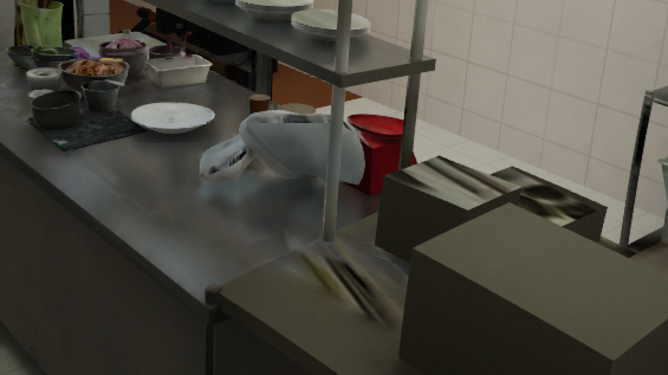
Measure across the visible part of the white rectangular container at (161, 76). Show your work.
Actual size ~ 22.1 cm
Opposite edges: (149, 74), (209, 67)
Size in pixels = sqrt((209 - 149)**2 + (74 - 67)**2) = 60 px
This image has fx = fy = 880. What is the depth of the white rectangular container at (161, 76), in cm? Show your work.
Depth = focal length * actual size / size in pixels = 880 * 22.1 / 60 = 324.1 cm
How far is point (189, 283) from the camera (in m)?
1.968
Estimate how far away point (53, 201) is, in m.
2.463
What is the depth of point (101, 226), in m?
2.204
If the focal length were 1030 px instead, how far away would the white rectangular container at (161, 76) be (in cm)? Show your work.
Depth = focal length * actual size / size in pixels = 1030 * 22.1 / 60 = 379.4 cm
